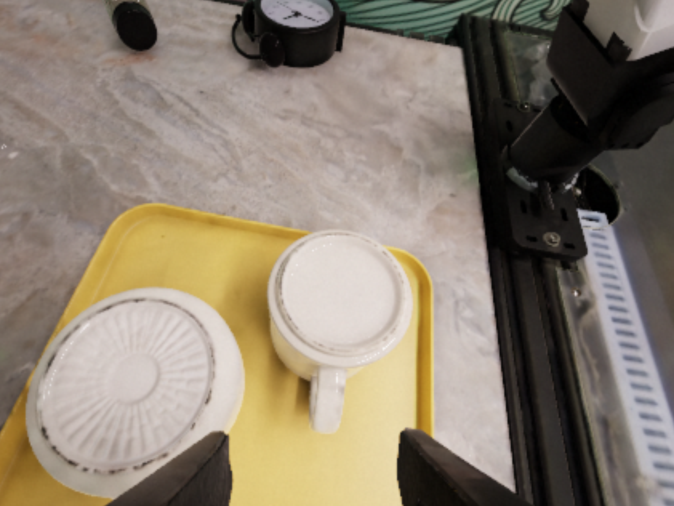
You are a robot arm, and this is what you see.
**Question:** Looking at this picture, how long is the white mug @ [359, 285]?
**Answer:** around 10.5 cm

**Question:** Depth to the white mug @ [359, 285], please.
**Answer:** around 18.3 cm

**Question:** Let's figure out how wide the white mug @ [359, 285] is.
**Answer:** around 7.3 cm

